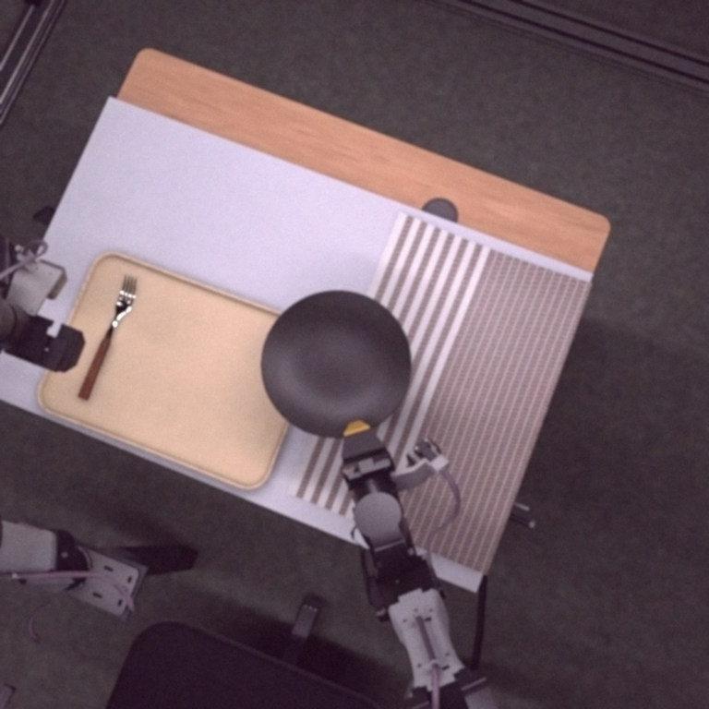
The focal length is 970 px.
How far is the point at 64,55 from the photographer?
2.353 meters

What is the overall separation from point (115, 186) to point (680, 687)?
4.896ft

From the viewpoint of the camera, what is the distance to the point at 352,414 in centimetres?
133.2

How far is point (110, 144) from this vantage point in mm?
1537

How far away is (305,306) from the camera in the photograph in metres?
1.361

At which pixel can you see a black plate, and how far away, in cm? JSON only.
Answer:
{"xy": [320, 368], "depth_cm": 135.2}

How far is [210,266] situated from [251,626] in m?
0.929

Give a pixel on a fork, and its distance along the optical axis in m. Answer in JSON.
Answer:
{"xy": [88, 383], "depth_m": 1.453}

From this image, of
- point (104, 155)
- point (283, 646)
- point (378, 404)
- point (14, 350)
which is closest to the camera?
point (14, 350)

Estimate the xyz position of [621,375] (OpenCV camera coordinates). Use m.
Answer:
(0.586, 0.046, 2.123)

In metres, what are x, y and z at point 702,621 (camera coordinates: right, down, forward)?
(0.724, 0.557, 2.019)

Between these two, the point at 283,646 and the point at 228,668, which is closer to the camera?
the point at 228,668

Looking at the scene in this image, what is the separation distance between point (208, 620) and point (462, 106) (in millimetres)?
1295

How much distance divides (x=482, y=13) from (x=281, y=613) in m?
1.436

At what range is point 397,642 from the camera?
6.733 feet

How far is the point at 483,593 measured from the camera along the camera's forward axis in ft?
6.705

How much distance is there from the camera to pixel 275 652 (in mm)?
2065

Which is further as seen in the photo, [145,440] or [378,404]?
[145,440]

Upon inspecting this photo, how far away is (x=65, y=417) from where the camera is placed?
1.444 metres
